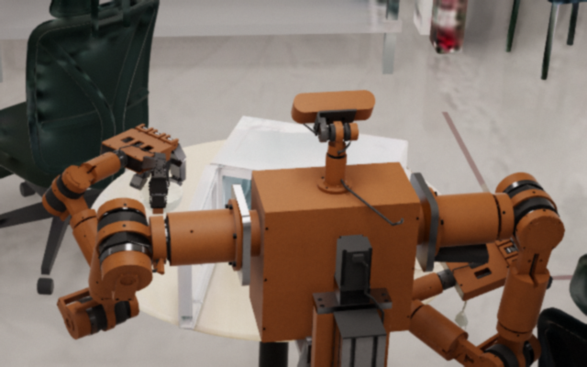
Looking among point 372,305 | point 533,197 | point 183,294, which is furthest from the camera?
point 183,294

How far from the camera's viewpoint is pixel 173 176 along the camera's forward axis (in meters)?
3.177

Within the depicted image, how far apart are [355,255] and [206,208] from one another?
35.18 inches

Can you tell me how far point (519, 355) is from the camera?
2.690 m

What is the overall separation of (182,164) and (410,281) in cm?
82.1

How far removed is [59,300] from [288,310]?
0.518m

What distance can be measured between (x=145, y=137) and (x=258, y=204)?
67.5cm

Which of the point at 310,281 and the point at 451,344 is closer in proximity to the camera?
the point at 310,281

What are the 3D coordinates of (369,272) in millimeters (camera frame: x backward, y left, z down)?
(-2355, -136, 161)

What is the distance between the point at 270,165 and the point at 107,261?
890mm

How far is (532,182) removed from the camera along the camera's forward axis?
8.574 feet

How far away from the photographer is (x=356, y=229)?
2.443m

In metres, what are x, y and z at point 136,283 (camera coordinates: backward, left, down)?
(-2.419, 0.291, 0.186)

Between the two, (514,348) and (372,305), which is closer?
(372,305)

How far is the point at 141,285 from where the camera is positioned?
2433 mm

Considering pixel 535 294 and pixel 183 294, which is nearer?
pixel 535 294

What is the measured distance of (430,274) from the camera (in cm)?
288.0

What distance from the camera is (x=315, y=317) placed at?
2.376 metres

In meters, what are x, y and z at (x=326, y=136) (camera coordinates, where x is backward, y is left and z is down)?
(-2.407, -0.062, -0.087)

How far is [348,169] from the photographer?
254.2 cm

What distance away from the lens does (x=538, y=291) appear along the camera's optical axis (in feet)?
8.473

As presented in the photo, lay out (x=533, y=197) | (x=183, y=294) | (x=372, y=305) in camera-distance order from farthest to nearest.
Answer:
(x=183, y=294)
(x=533, y=197)
(x=372, y=305)

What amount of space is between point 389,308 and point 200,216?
392mm
